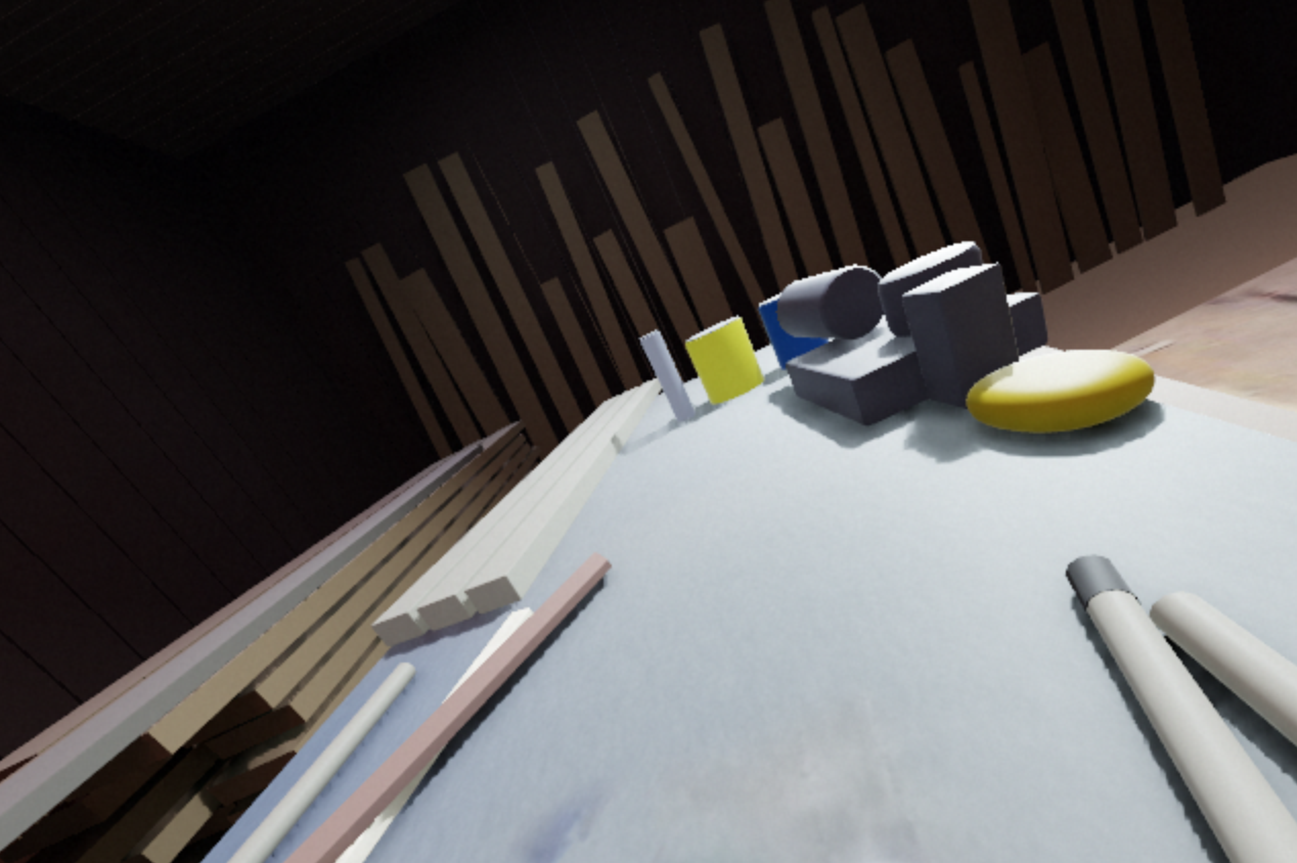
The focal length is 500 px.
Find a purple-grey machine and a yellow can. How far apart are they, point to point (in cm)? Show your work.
Purple-grey machine: pixel (937, 354), depth: about 41.7 cm
Yellow can: pixel (719, 362), depth: about 82.3 cm
Gap across the image: about 18.0 cm
Depth gap = 82.3 - 41.7 = 40.6 cm
Straight-line distance = sqrt(gap across the image^2 + depth gap^2) = sqrt(18.0^2 + 40.6^2) = 44.4 cm
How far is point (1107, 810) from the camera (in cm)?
14.4
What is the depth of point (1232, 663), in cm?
15.1
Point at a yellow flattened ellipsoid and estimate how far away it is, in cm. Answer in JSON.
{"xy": [1042, 385], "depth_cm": 32.3}
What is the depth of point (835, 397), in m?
0.520
